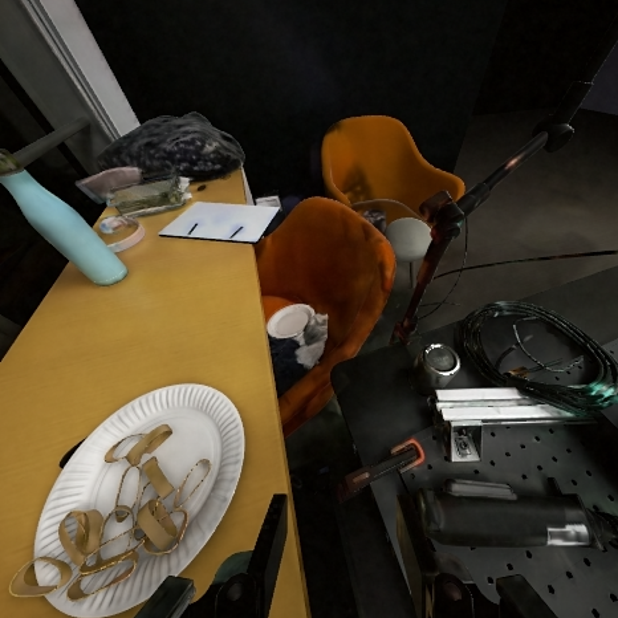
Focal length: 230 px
The silver metal cup at column 442, row 364 lies roughly 10 inches from the fingertips.
The separation between the fingertips and the white paper plate at column 222, row 443 measures 11 inches.
To face the tan rubber band at column 77, row 560 head-on, the hand should translate 11 inches left and 6 inches down.
To center on the spot at column 56, row 604, the arm must translate left.
To line up with the spot at column 544, row 541, the gripper must shift right.
